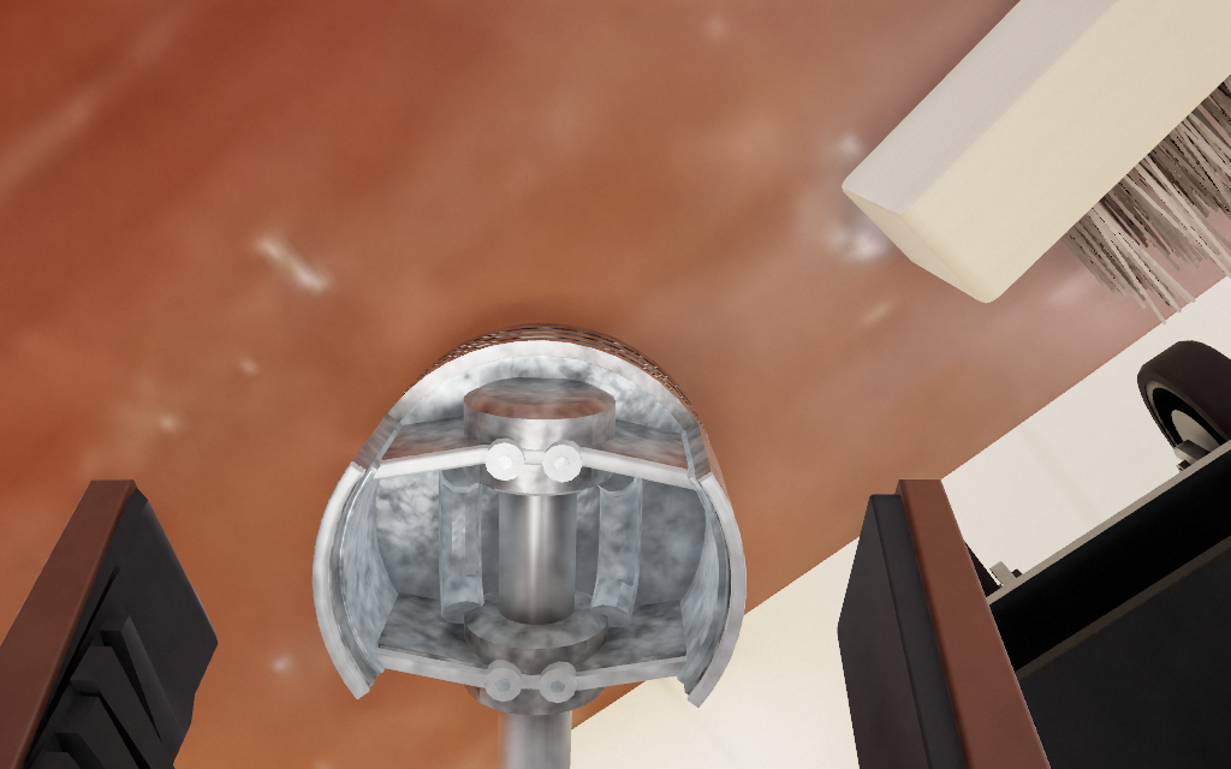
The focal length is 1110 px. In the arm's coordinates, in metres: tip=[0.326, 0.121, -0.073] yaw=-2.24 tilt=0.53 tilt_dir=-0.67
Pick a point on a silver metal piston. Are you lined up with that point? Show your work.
Silver metal piston: pixel (592, 501)
Spot straight below the gripper: (532, 516)
Gap right in the picture ~ 0.007 m
Gap up in the picture ~ -0.002 m
Picture right, in the arm's axes = (cos(yaw), sin(yaw)) = (cos(-2.24), sin(-2.24)) = (-0.620, -0.784)
Picture up, in the arm's axes = (-sin(yaw), cos(yaw)) = (0.784, -0.620)
Move = gap right * picture right + gap up * picture up = 0.007 * (-0.620, -0.784) + (-0.002) * (0.784, -0.620) = (-0.006, -0.004) m
New position = tip + move = (0.326, 0.121) + (-0.006, -0.004) = (0.320, 0.117) m
Distance to move = sqrt((-0.006)**2 + (-0.004)**2) = 0.007 m
Lined up (within 0.02 m)? 0.007 < 0.02, so yes
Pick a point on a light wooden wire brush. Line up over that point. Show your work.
Light wooden wire brush: pixel (970, 165)
Spot straight below the gripper: (532, 516)
Gap right in the picture ~ 0.049 m
Gap up in the picture ~ 0.043 m
Picture right, in the arm's axes = (cos(yaw), sin(yaw)) = (cos(-2.24), sin(-2.24)) = (-0.620, -0.784)
Picture up, in the arm's axes = (-sin(yaw), cos(yaw)) = (0.784, -0.620)
Move = gap right * picture right + gap up * picture up = 0.049 * (-0.620, -0.784) + 0.043 * (0.784, -0.620) = (0.003, -0.065) m
New position = tip + move = (0.326, 0.121) + (0.003, -0.065) = (0.329, 0.056) m
Distance to move = sqrt(0.003**2 + (-0.065)**2) = 0.065 m
Lined up before the move (within 0.02 m)? 0.065 >= 0.02, so no
